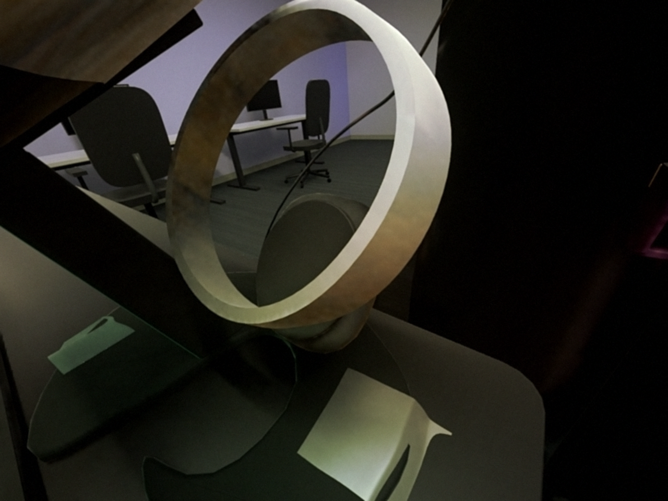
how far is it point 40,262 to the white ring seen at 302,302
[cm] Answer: approx. 36.1 centimeters
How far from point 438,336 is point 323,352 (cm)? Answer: approx. 8.8 centimeters
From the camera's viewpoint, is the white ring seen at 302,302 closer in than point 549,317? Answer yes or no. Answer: yes
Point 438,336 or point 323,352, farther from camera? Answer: point 438,336
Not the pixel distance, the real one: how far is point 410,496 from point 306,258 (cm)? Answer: approx. 8.9 centimeters
